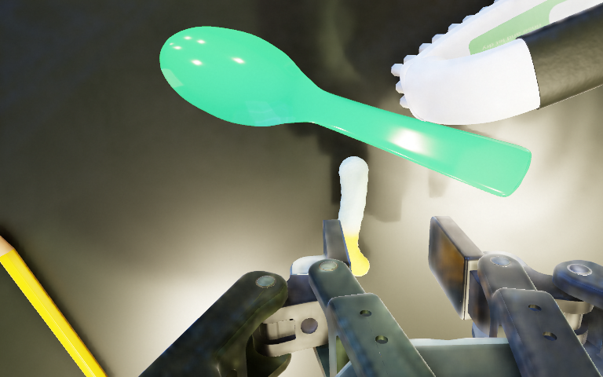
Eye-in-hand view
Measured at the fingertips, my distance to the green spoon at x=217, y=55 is 0.097 m.
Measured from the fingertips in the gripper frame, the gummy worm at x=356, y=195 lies 0.011 m left, 0.014 m up and 0.012 m forward.
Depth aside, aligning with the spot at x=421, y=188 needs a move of 0.019 m right and 0.014 m up.
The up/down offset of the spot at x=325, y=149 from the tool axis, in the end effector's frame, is 0.031 m up.
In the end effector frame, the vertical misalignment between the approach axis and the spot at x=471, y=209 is 0.004 m up.
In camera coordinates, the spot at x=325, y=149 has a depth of 0.181 m.
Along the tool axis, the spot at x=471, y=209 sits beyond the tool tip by 0.024 m.
